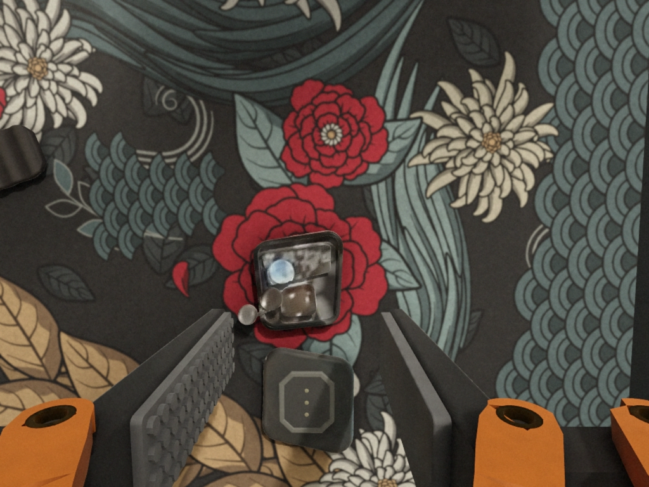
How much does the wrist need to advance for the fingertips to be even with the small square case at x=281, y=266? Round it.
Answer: 3 cm ahead.
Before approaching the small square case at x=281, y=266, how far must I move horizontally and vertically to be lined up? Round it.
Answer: 1 cm left and 2 cm up, then it's aligned.
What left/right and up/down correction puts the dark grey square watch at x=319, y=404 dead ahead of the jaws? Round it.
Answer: 0 cm right and 4 cm down, then it's aligned.
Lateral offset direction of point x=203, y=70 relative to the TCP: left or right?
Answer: Left!
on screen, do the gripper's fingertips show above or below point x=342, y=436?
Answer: The gripper's fingertips appear above point x=342, y=436 in the picture.
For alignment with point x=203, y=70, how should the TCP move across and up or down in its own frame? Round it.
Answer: To line the gripper up with point x=203, y=70 in its own frame, it should move 4 cm left and 10 cm up.
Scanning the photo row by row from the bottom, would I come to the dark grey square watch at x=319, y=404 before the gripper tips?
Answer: Yes.
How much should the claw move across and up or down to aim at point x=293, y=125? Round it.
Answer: Needs 1 cm left and 7 cm up to point at point x=293, y=125.
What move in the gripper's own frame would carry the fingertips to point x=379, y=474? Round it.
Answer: It's 3 cm right, 7 cm down and 4 cm forward.
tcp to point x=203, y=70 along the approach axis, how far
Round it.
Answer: 4 cm from the fingertips.
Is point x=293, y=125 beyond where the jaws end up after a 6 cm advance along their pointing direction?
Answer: No
